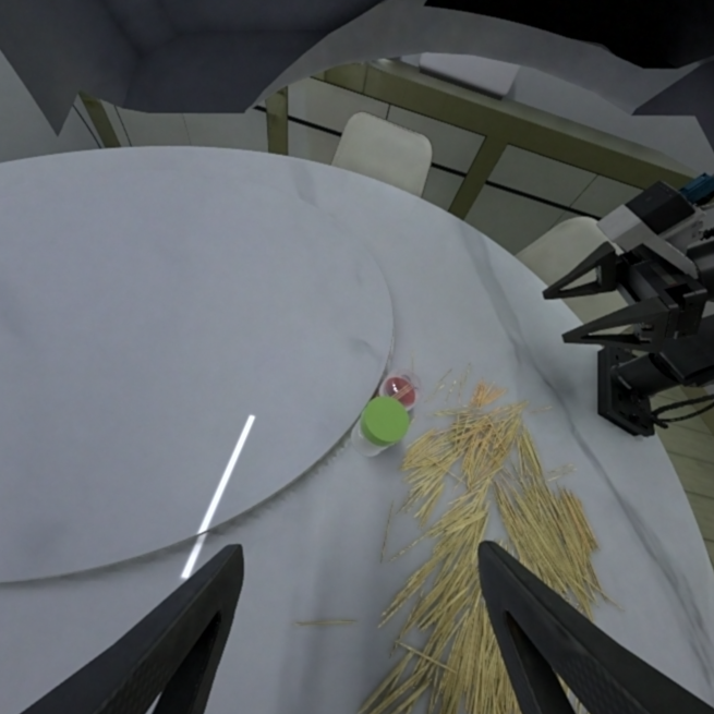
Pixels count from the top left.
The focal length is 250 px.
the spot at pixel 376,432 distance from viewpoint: 25.3 centimeters
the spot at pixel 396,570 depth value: 26.6 centimeters
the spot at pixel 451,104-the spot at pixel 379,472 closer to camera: the spot at pixel 379,472
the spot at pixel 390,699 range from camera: 21.7 centimeters
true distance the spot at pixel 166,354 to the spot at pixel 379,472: 30.3 centimeters
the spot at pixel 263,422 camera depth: 28.5 centimeters
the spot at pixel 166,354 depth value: 30.1 centimeters
